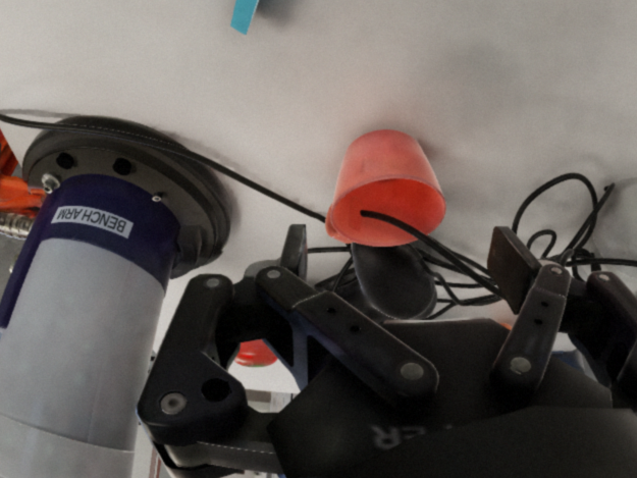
Q1. Is pixel (x=373, y=446) nearer the camera than pixel (x=459, y=146), or is it the reverse? Use a full sentence.
A1. Between pixel (x=459, y=146) and pixel (x=373, y=446), the nearer to the camera turns out to be pixel (x=373, y=446).

Q2. In this picture, how far from the camera is pixel (x=617, y=17)? Use a full sentence.
A2. Along the camera's viewing axis, pixel (x=617, y=17) is 12.0 cm out.

Q3. Report the depth value at pixel (x=473, y=3). Use a full sentence.
A3. From the viewpoint of this photo, pixel (x=473, y=3) is 13.0 cm away.

Q4. how far away is pixel (x=418, y=389) from the camera in this shot
Use a full sentence.
A4. The depth of pixel (x=418, y=389) is 7.2 cm.

Q5. What distance is pixel (x=6, y=433) from the camera at? Use a full sentence.
A5. The estimated depth of pixel (x=6, y=433) from the camera is 12.1 cm.

Q6. Depth reading at pixel (x=336, y=192)? Use a full sentence.
A6. The distance from the camera to pixel (x=336, y=192) comes out to 18.6 cm.

Q7. What is the Euclidean distance between pixel (x=617, y=17) and pixel (x=336, y=192)? Use a full sentence.
A7. The distance of pixel (x=617, y=17) from pixel (x=336, y=192) is about 16.5 cm.

Q8. dist pixel (x=6, y=433) to pixel (x=459, y=146)? Use a full sentence.
A8. Pixel (x=459, y=146) lies at a distance from pixel (x=6, y=433) of about 27.5 cm.

